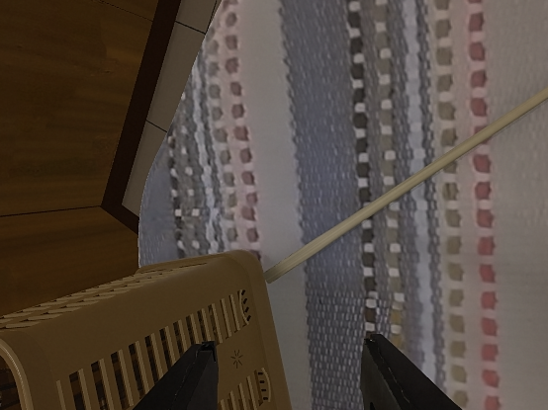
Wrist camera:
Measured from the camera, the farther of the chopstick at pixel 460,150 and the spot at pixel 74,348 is the chopstick at pixel 460,150.
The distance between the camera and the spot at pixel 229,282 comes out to 230 mm.
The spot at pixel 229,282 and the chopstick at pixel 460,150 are 138 mm apart.
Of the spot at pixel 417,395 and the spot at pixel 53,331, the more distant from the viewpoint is the spot at pixel 53,331.
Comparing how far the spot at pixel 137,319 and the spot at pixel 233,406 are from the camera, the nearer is the spot at pixel 137,319.
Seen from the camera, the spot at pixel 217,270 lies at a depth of 230 mm.
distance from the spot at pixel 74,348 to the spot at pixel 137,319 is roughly 29 mm
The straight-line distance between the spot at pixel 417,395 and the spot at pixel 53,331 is 129 mm.
